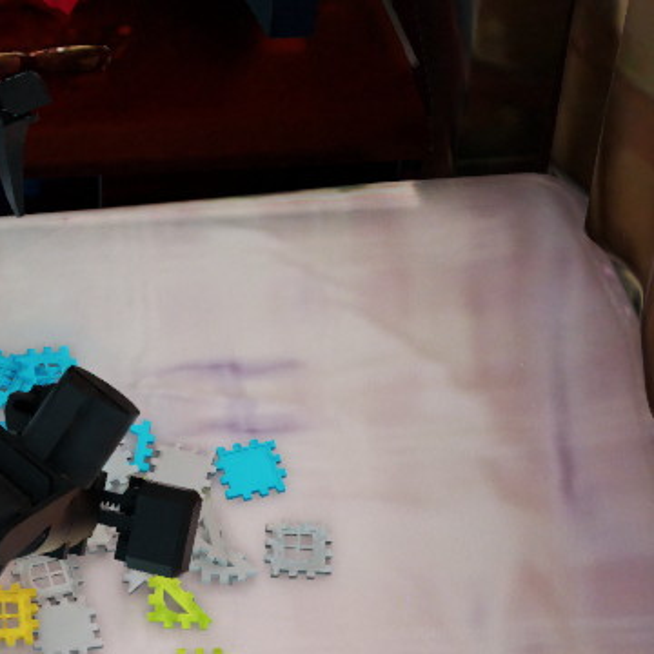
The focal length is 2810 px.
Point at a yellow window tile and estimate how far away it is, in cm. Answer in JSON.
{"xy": [22, 602], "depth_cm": 223.5}
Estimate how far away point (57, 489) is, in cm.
181.1
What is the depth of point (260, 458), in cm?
231.8
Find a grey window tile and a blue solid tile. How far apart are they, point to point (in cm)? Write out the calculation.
Grey window tile: at (68, 571), depth ≈ 225.7 cm
Blue solid tile: at (258, 465), depth ≈ 231.4 cm
Difference across the image ≈ 17.7 cm
Depth difference = 231.4 - 225.7 = 5.7 cm
Total distance = √(difference across the image² + depth difference²) = √(17.7² + 5.7²) = 18.6 cm
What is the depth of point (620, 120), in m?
2.336
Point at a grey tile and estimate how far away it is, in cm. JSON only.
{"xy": [213, 538], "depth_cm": 225.8}
